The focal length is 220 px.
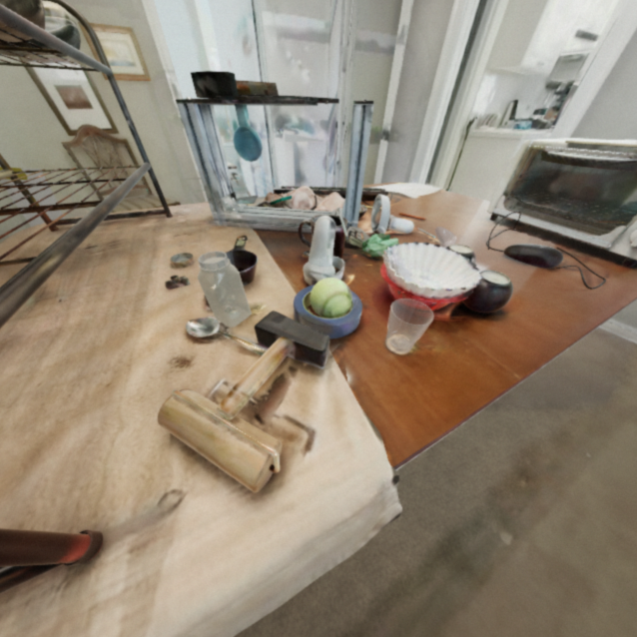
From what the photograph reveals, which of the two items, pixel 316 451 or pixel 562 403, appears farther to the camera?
pixel 562 403

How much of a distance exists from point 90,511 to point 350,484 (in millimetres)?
215

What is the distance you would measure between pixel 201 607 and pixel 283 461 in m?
0.094

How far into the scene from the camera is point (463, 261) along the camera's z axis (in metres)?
0.369

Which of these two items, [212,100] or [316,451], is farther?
[212,100]

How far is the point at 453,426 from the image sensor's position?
0.229 meters

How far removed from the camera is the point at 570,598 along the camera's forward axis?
2.052 feet

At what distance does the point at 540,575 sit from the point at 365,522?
0.992 metres

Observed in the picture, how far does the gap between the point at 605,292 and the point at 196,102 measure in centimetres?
91.1

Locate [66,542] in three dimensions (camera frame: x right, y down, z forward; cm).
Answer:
(-16.1, 14.3, 13.8)

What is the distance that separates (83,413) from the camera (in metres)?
0.233

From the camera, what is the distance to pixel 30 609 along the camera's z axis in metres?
0.141

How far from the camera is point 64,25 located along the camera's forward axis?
0.344 m

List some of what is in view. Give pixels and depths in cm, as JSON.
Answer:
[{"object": "yellow-green tennis ball", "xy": [328, 302], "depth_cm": 30.6}, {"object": "candle holder", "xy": [485, 302], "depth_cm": 33.8}, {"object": "metal utensil", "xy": [208, 323], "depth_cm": 32.7}, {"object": "dark wire rack", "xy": [12, 300], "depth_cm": 14.6}]

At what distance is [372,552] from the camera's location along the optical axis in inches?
26.99

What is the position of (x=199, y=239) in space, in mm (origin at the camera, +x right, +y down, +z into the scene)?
(-316, -211, 569)

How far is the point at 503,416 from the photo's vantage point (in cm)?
100.0
